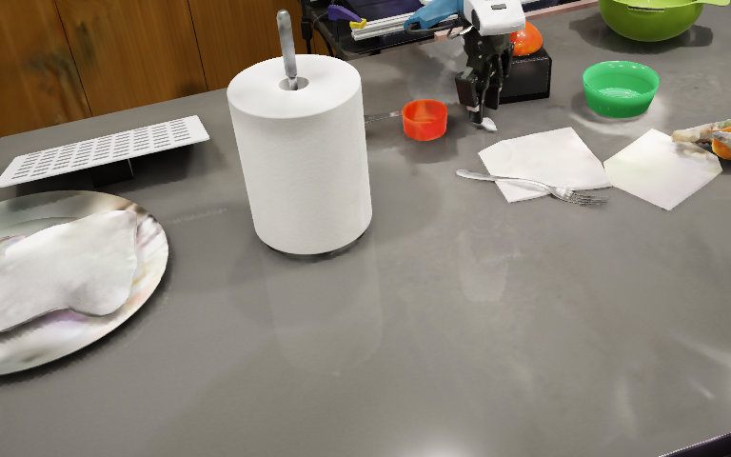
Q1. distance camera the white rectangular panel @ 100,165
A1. 1236 millimeters.

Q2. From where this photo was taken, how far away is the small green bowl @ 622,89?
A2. 1360 millimeters.

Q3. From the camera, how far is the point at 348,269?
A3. 1061 millimeters.

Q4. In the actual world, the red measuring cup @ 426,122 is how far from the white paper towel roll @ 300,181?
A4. 340 millimeters.

